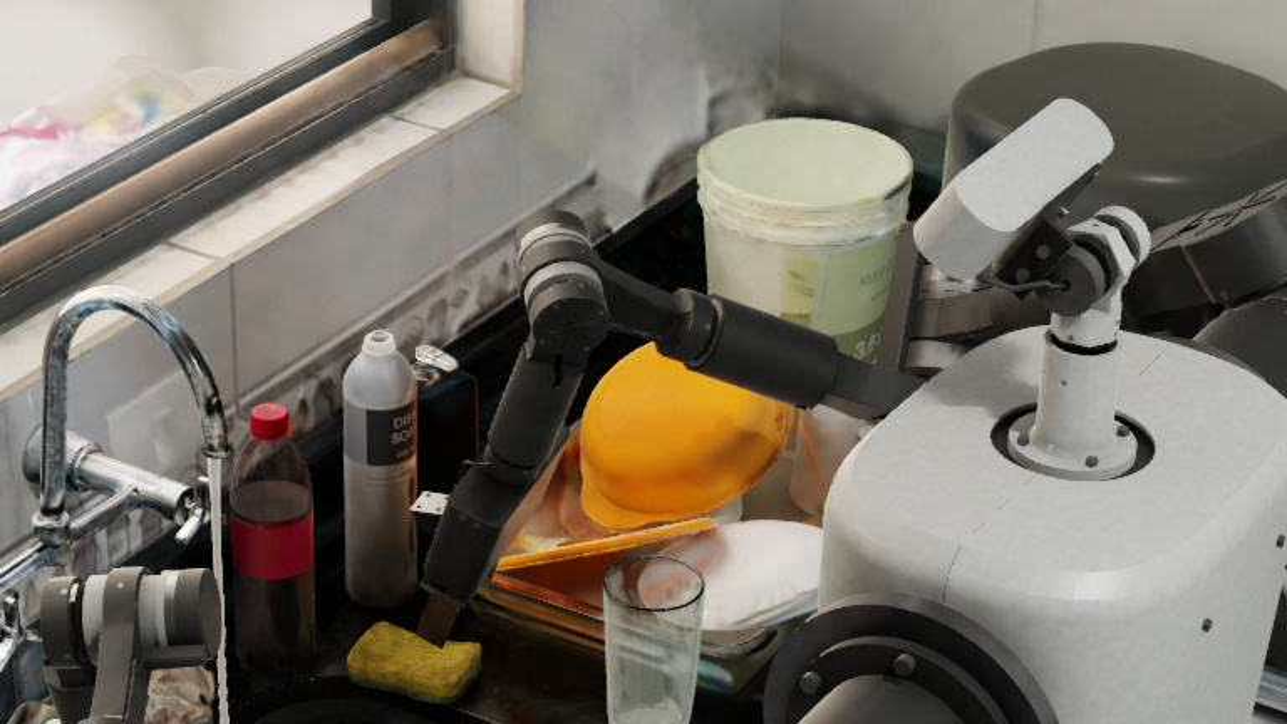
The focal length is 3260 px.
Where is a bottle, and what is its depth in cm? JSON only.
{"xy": [262, 557], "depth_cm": 248.9}
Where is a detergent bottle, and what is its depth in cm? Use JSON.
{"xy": [392, 490], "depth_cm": 257.6}
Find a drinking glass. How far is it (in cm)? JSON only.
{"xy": [646, 639], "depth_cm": 241.2}
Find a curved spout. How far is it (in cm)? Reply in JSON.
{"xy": [211, 404], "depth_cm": 211.6}
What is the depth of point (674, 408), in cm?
267.2
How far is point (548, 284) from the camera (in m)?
2.314
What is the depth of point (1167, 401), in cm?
186.0
